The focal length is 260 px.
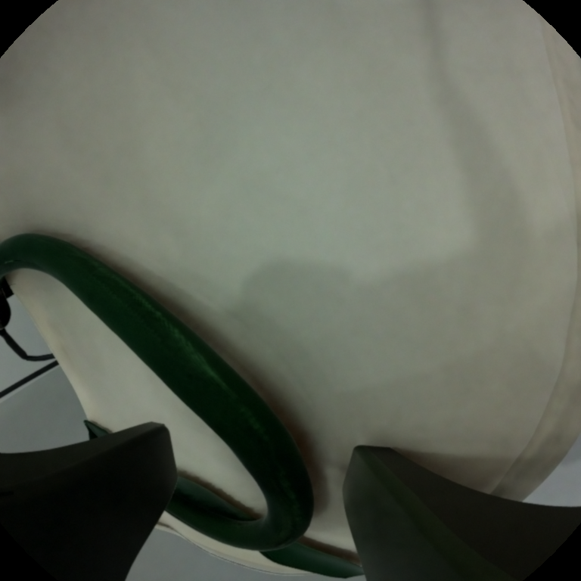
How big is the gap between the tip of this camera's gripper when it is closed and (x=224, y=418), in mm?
28

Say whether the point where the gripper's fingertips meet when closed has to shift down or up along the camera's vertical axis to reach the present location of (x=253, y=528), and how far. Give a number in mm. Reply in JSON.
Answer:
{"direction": "down", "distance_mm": 36}

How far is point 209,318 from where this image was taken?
0.201 ft

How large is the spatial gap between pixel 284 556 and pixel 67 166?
0.180 meters

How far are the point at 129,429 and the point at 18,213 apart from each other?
0.097 metres

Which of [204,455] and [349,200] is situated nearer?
[349,200]

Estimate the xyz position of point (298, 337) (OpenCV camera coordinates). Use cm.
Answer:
(0.2, 1.0, 5.3)

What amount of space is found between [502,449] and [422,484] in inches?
0.89

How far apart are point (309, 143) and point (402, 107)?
1.7 cm

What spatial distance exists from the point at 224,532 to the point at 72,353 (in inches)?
4.57

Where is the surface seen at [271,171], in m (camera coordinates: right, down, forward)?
(-0.003, -0.021, 0.042)

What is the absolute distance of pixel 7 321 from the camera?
0.110 m

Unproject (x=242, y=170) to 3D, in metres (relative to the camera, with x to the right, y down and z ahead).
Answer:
(-0.009, -0.022, 0.043)

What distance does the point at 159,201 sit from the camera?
0.051 m

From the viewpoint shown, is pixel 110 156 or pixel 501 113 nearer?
pixel 501 113

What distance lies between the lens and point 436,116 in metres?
0.030

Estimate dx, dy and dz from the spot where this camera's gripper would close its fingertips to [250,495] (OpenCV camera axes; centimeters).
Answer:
(-0.6, 3.3, 2.0)

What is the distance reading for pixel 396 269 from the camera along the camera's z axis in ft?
0.131

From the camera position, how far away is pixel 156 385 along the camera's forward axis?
8.1 centimetres

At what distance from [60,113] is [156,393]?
10.0cm

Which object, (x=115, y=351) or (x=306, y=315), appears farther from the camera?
(x=115, y=351)

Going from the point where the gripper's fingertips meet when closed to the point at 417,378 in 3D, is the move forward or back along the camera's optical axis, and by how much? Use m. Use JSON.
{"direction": "back", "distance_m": 0.017}

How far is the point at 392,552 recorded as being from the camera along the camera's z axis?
0.024m

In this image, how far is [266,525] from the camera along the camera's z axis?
57mm

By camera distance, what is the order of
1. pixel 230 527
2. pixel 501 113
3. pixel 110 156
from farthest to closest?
1. pixel 230 527
2. pixel 110 156
3. pixel 501 113

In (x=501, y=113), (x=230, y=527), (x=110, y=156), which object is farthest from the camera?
(x=230, y=527)

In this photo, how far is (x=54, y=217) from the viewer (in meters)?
0.060
